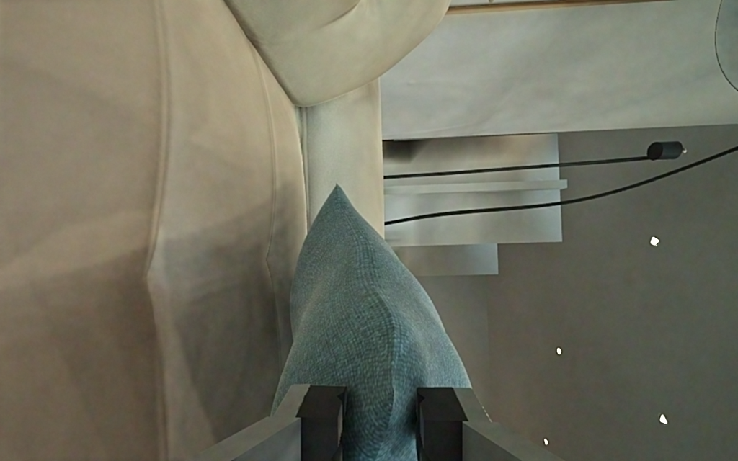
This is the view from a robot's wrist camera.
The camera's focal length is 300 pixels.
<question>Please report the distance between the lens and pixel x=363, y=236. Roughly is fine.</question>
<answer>About 0.26 m from the camera.</answer>
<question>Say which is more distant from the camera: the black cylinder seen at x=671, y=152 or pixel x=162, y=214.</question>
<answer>Farther: the black cylinder seen at x=671, y=152</answer>
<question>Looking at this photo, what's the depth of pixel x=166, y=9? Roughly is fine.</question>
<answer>Roughly 0.20 m from the viewpoint.</answer>
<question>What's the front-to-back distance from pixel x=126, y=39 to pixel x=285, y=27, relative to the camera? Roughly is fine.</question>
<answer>Looks like 0.21 m.</answer>
